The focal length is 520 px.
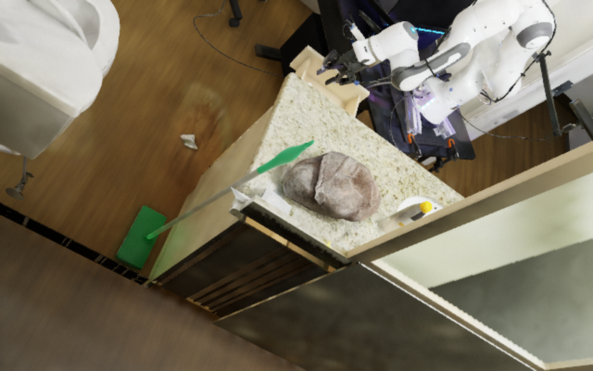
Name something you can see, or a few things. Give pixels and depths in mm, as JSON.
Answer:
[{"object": "mop", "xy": [145, 232], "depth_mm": 2058}]

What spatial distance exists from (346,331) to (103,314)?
2.894 ft

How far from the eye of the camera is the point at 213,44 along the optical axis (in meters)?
2.68

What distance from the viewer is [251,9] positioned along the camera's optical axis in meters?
2.94

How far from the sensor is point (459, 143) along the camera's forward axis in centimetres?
229.8

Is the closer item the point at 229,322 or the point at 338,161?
the point at 338,161

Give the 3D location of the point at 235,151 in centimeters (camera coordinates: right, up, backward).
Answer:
(-22.5, 12.5, -191.1)

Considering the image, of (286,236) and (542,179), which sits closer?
(542,179)

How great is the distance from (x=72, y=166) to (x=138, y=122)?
360mm

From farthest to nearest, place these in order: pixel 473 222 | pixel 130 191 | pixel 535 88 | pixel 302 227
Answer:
pixel 535 88
pixel 130 191
pixel 302 227
pixel 473 222

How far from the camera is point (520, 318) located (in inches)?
56.55

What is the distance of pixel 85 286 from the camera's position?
187.8 centimetres

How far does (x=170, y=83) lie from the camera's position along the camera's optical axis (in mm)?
2431

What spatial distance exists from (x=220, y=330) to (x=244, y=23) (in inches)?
65.85

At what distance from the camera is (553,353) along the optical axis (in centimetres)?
155.0

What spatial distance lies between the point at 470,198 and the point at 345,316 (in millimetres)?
750

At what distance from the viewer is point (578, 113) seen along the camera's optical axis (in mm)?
1935

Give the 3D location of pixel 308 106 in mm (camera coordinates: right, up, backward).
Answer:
(38, 257, -1672)
